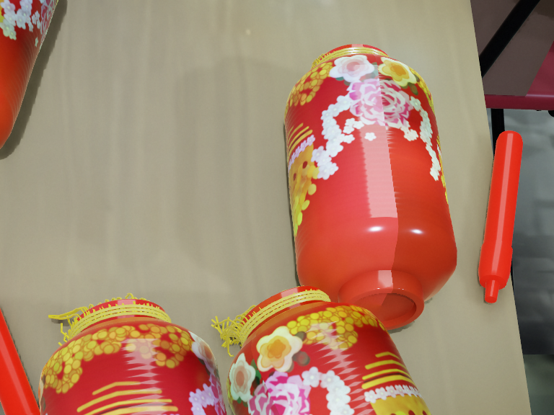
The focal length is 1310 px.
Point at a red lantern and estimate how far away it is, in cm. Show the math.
Location: (374, 257)
Opposite edges: (290, 194), (445, 180)
Span in the image = √((445 - 290)² + (194 - 180)²) = 156 px
Actual span ≈ 10.5 cm
Distance from the camera = focal length · actual span / span in the image = 1310 · 10.5 / 156 = 88.2 cm
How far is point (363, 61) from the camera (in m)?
0.906
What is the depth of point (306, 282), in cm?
86.7
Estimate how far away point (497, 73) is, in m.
1.472
